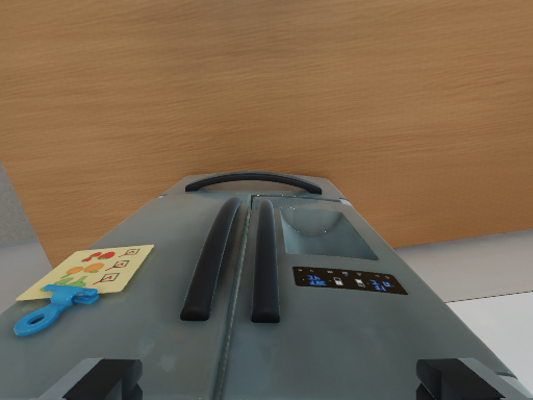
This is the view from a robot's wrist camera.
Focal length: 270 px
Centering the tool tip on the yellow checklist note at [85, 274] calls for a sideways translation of 16.5 cm left.
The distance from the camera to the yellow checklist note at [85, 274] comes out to 23.8 cm.
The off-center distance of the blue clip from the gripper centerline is 15.7 cm left.
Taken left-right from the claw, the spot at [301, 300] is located 2.4 cm right.
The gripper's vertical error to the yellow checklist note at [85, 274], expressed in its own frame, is 1.5 cm down.
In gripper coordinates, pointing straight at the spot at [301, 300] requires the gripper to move down.
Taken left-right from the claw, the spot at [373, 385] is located 5.4 cm right.
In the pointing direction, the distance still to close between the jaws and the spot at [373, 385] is 6.8 cm.
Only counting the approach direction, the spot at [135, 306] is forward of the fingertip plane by 12.3 cm.
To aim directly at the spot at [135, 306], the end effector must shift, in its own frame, down.
